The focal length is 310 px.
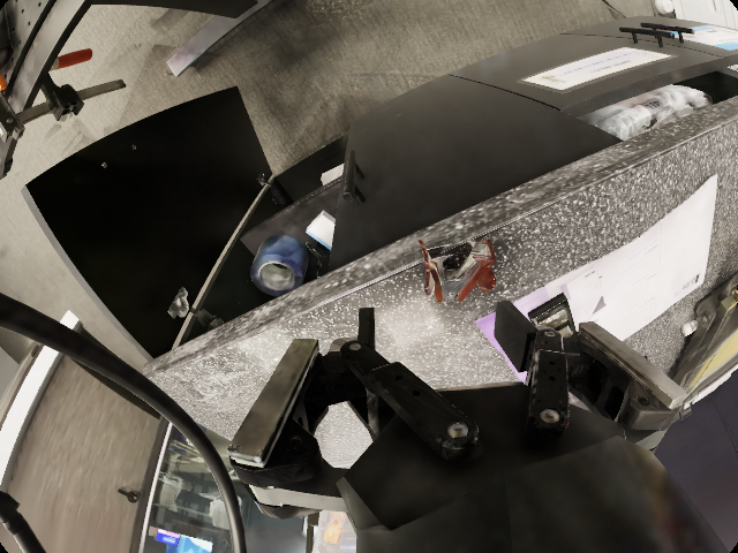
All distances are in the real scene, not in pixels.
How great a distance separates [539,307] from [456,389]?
0.183 meters

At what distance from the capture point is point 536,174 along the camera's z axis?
0.759ft

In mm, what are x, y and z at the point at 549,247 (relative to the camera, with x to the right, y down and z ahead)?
(133, -22, 204)

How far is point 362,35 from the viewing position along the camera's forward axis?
74.3 cm

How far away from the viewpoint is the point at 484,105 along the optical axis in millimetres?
409

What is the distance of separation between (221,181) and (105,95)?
833mm

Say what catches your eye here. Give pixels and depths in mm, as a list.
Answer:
- blue tape roll (278,252): 585 mm
- staple remover (459,285): 202 mm
- black panel (148,270): 380 mm

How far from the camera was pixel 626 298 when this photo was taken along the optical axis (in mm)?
240

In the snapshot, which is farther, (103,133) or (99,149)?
(103,133)

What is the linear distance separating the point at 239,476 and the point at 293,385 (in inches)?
1.28

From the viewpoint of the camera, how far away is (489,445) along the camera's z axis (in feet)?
0.227

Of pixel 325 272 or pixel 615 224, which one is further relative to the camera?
pixel 325 272

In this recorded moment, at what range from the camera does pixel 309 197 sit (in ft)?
1.918

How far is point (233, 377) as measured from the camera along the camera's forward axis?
0.305 meters

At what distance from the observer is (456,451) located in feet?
0.207

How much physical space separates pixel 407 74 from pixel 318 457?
101.9 cm

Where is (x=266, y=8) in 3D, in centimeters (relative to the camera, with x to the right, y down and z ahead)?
(-30.7, -80.7, 66.5)

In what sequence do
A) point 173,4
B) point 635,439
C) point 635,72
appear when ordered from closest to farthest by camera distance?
point 635,439, point 635,72, point 173,4
